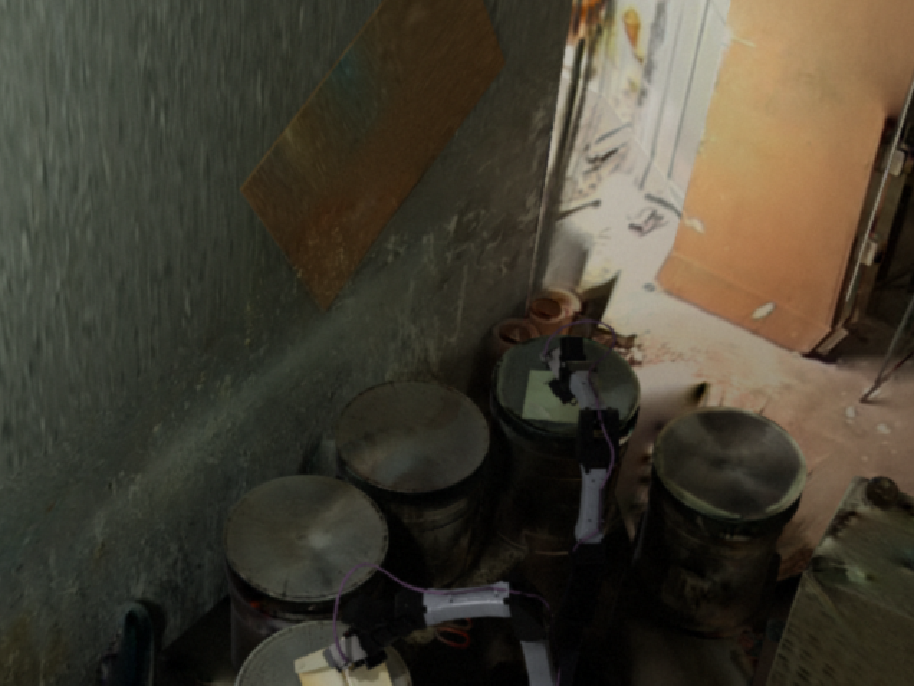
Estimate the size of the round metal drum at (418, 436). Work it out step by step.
True size ≈ 38.0 cm
Endpoints: (335, 436), (488, 436)
Apparent size = 488 − 335 = 153 px
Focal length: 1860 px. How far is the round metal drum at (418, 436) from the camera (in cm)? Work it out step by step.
Distance from the camera = focal length × true size ÷ apparent size = 1860 × 38.0 ÷ 153 = 462.0 cm
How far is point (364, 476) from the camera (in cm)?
450.5
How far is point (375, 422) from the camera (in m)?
4.651
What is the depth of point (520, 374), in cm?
482.4
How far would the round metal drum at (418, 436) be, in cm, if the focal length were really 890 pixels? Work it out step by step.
Distance from the camera = focal length × true size ÷ apparent size = 890 × 38.0 ÷ 153 = 221.0 cm
